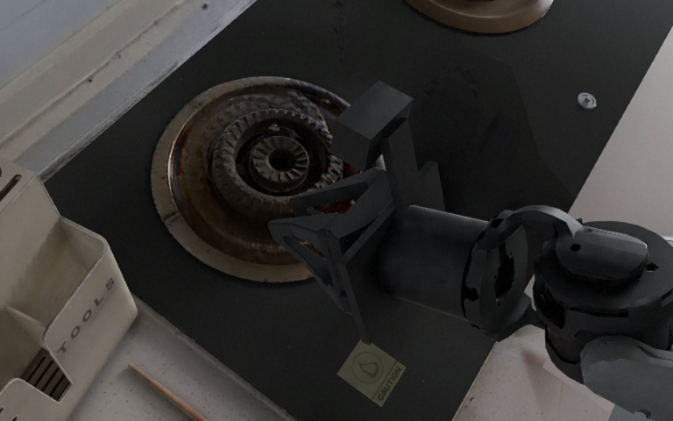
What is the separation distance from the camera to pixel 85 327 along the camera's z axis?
43.4 centimetres

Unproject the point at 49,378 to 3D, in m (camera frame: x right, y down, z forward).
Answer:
(-0.221, 0.129, 0.486)

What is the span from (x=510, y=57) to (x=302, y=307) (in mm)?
386

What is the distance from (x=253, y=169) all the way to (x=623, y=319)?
1.202 ft

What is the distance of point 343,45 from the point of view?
68.7 cm

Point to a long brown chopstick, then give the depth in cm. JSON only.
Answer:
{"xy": [159, 388], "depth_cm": 49.3}

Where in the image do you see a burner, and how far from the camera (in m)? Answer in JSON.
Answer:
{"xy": [241, 202], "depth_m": 0.552}

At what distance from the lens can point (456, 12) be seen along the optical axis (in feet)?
2.385

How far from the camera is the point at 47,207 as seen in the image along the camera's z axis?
1.332ft

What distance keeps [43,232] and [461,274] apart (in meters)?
0.271

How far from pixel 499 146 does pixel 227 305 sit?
324 millimetres

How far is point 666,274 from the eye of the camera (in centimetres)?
28.3

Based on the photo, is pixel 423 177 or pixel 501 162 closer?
pixel 423 177

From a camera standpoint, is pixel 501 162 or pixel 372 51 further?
pixel 372 51

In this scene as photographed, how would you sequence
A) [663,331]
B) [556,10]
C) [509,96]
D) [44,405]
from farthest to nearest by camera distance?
[556,10] > [509,96] > [44,405] > [663,331]

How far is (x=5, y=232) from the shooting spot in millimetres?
375

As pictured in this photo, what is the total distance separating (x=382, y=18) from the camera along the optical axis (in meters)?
0.715

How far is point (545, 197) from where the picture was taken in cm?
63.3

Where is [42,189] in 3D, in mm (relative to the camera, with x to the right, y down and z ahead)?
(-183, -13, 392)
